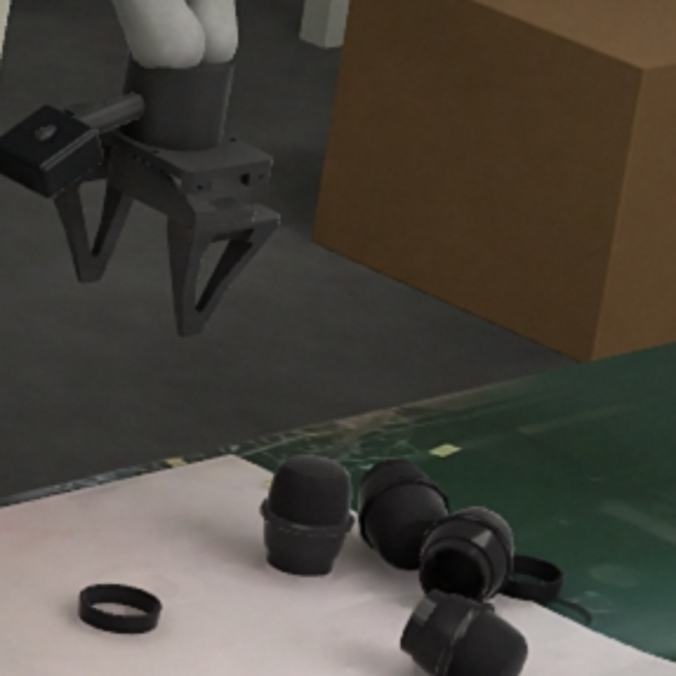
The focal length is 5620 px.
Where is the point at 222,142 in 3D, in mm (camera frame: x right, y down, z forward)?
(-61, -104, 2995)

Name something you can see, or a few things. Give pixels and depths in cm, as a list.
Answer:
- black ring [144,625]: 292.9 cm

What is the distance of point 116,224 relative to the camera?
10.017 feet

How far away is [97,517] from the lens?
10.101 feet

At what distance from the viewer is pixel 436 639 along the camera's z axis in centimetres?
290.2

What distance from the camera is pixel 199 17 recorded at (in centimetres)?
296.7

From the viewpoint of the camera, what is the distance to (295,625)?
9.760 feet

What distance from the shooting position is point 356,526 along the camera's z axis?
3.125m

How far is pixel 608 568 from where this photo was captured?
3130mm

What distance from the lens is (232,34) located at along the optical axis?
9.758ft
